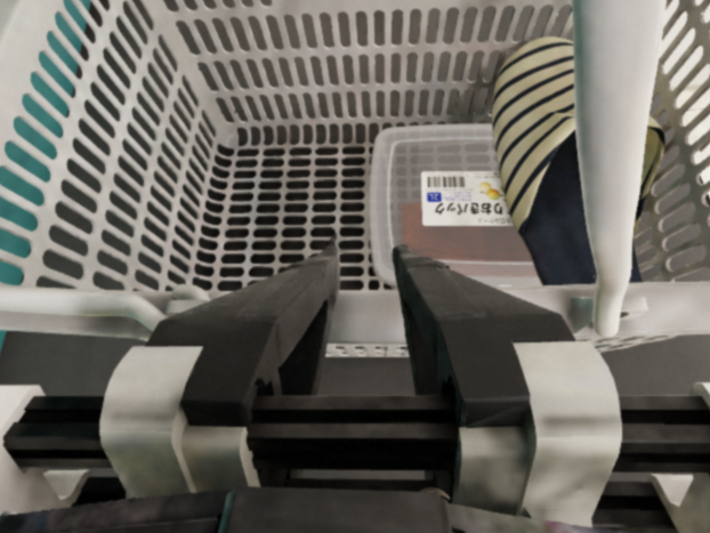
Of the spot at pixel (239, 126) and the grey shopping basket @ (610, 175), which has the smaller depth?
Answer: The grey shopping basket @ (610, 175)
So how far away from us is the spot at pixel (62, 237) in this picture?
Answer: Around 494 millimetres
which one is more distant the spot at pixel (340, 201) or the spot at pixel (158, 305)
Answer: The spot at pixel (340, 201)
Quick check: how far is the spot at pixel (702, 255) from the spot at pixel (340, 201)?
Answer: Around 355 millimetres
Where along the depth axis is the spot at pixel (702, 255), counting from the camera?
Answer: Around 443 millimetres
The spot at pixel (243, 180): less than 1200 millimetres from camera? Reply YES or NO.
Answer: YES
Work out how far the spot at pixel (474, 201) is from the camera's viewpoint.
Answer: Around 380 millimetres
